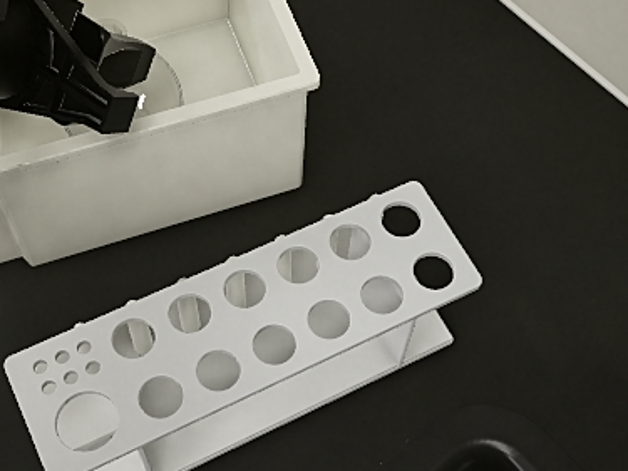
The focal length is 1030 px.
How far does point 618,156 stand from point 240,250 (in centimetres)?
25.9

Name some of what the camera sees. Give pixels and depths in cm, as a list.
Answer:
- white test tube rack (131,408): 49.6 cm

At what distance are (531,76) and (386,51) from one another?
4.01 inches

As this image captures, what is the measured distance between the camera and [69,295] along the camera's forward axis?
2.043ft

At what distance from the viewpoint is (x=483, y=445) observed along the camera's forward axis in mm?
586

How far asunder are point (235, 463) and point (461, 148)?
0.842ft

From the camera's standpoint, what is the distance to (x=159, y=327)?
51.7cm

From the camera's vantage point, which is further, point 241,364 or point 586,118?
point 586,118

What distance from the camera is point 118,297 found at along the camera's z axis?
623 millimetres

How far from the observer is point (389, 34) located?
28.63 inches

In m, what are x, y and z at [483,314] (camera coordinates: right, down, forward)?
(0.103, 0.048, 0.628)

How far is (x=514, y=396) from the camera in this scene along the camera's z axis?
603 mm

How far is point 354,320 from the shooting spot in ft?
1.71

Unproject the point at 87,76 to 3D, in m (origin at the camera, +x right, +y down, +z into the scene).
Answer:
(-0.108, -0.076, 0.488)

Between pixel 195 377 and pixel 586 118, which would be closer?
pixel 195 377

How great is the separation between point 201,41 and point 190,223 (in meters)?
0.14

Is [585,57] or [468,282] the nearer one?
[468,282]

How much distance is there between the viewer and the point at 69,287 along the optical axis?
625 mm
